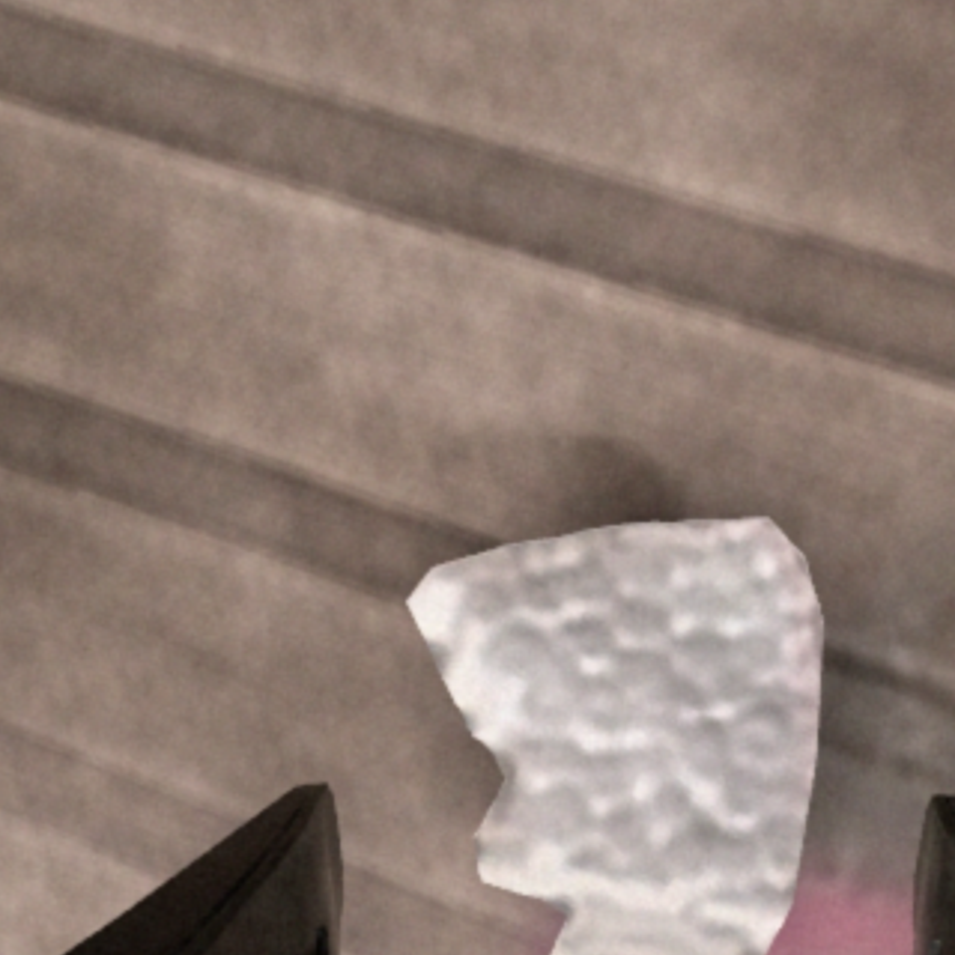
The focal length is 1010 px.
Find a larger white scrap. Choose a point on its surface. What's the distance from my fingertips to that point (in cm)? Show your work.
Where the fingertips would meet: pixel (622, 853), depth: about 9.3 cm
Larger white scrap: pixel (678, 714), depth: about 10.2 cm
Ahead = object depth - fingertip depth = 10.2 - 9.3 = 0.9 cm
Right of the fingertips: about 0.6 cm
Down from the fingertips: about -1.0 cm
Straight-line distance = sqrt(ahead^2 + right^2 + down^2) = sqrt(0.9^2 + 0.6^2 + (-1.0)^2) = 1.5 cm
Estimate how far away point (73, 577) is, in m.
0.13
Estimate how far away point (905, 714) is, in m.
0.11
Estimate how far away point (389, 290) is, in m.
0.12
